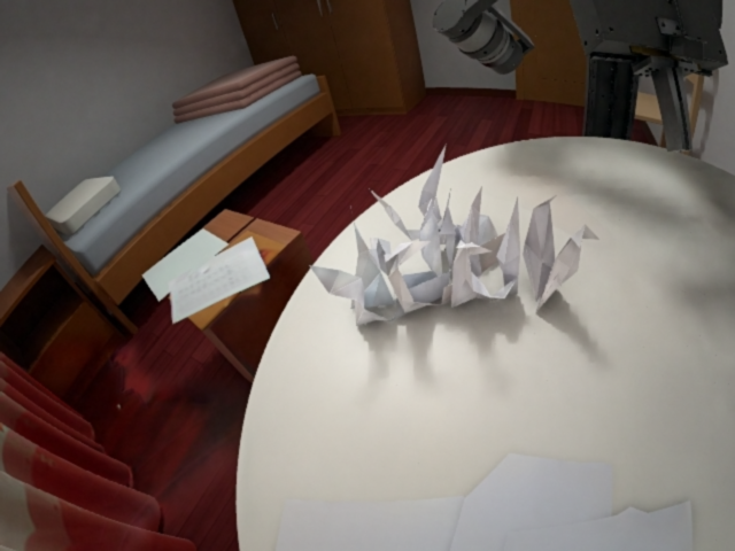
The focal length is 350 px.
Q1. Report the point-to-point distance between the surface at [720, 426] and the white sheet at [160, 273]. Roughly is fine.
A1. I'd say 1.24 metres.

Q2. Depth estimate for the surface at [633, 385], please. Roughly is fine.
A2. It's roughly 0.20 metres from the lens.

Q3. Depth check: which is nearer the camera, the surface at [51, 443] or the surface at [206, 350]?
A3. The surface at [51, 443] is closer.

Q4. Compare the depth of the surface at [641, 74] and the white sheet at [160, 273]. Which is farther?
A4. That would be the white sheet at [160, 273].

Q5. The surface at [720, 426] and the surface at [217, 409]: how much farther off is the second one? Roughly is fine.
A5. That's about 0.98 metres.

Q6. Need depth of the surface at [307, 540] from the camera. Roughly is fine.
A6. The surface at [307, 540] sits about 0.18 metres away.

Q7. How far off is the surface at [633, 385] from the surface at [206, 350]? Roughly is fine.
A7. Somewhere around 1.45 metres.

